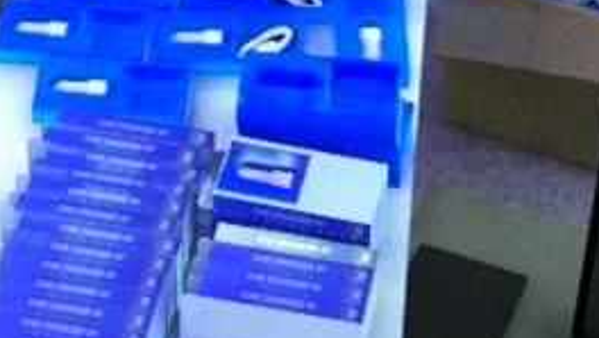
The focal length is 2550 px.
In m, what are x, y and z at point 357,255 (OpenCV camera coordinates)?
(0.056, 0.083, 2.457)

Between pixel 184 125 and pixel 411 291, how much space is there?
67.8 centimetres

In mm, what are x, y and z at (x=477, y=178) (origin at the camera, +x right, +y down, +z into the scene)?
(257, 13, 3680)

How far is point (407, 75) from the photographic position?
272.0 centimetres

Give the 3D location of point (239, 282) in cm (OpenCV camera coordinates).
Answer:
(-5.7, 10.8, 242.9)

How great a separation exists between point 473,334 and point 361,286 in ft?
2.658

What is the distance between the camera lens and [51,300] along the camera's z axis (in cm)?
240.6

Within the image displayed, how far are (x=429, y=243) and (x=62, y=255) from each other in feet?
3.185

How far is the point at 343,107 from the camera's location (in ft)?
8.439

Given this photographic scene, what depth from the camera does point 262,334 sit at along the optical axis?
2.438 meters

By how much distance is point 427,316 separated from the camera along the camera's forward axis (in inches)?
127.43

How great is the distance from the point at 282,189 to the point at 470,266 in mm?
841

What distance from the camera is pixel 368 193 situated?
2.495 m

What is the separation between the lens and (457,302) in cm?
325.4

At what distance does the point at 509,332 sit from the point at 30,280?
0.968m

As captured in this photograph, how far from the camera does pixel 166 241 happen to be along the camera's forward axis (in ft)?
8.076

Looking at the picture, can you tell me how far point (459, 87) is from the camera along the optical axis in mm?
3681
